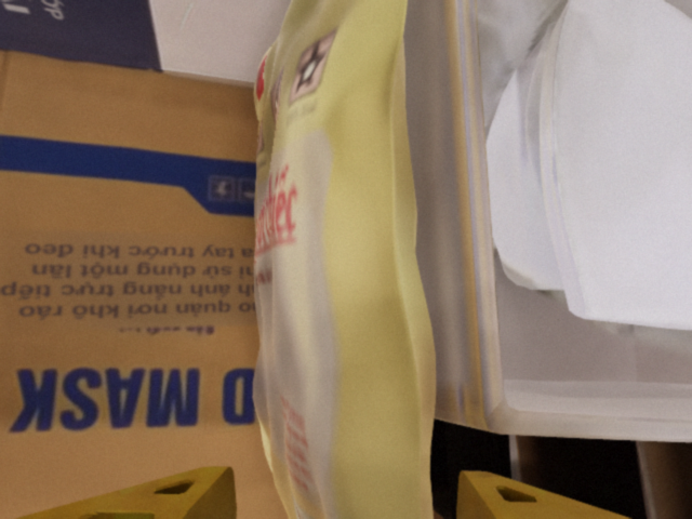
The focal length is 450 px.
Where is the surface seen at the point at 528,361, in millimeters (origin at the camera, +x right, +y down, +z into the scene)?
(105, 59, 260)

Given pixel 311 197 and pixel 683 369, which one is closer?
pixel 311 197

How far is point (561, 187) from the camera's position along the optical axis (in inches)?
5.20

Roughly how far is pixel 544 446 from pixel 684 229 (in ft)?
1.506

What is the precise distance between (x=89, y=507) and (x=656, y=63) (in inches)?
7.77

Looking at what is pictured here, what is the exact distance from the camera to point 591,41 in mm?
143

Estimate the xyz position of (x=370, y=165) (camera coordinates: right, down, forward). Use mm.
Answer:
(5, -19, 93)

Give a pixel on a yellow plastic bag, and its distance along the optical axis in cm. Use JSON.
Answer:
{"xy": [353, 397], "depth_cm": 9.1}

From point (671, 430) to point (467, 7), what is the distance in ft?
0.297

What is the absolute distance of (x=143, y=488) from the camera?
7.7 centimetres

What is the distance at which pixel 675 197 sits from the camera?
147 millimetres

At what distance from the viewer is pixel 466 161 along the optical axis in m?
0.086

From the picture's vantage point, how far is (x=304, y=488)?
11.2cm

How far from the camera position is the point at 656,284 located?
0.139 m

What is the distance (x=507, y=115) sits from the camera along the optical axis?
207mm

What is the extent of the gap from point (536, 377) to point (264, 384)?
6.76 inches

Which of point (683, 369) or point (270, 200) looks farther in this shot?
point (683, 369)

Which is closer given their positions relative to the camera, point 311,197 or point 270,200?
point 311,197
